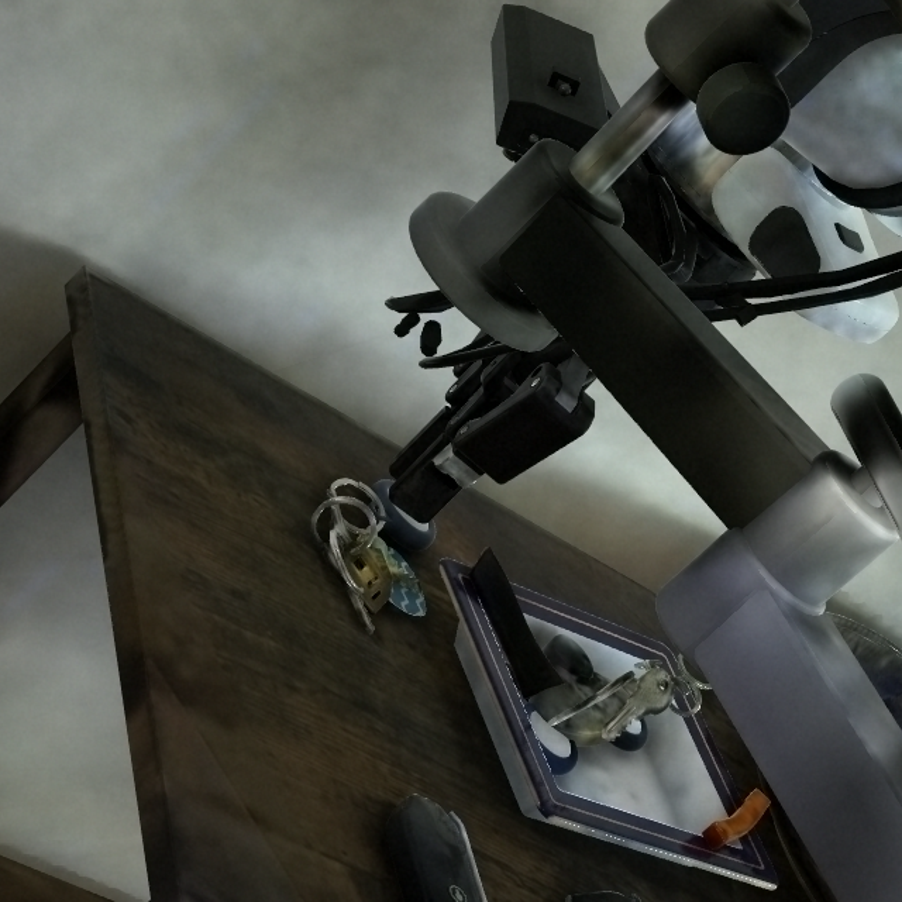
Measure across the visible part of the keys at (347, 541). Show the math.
Real span ≈ 5.2 cm
Edge pixels: (322, 503), (388, 600)
Span in the image = √((388 − 322)² + (600 − 503)²) = 117 px
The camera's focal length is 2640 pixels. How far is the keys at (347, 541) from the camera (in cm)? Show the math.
Depth = focal length × real span / span in the image = 2640 × 5.2 / 117 = 117.3 cm
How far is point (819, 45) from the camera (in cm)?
86.4
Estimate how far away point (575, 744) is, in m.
1.16
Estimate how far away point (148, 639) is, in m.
0.99
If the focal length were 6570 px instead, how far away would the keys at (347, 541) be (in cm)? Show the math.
Depth = focal length × real span / span in the image = 6570 × 5.2 / 117 = 292.0 cm
